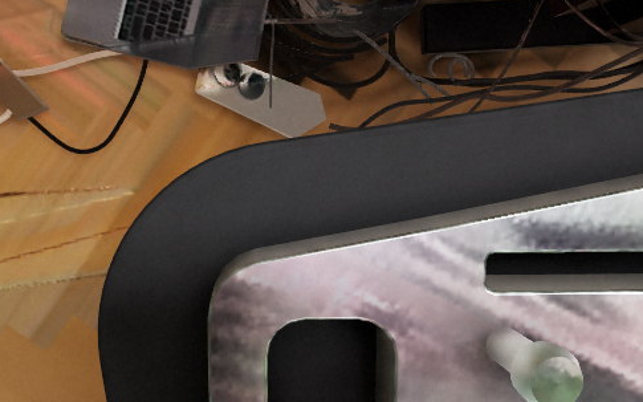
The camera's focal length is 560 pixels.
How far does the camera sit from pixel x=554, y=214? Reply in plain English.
The camera is 5.4in from pixel x=554, y=214.
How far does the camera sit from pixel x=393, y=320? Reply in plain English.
The camera is 5.2in from pixel x=393, y=320.
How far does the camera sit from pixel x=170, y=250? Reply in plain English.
The camera is 5.7in from pixel x=170, y=250.
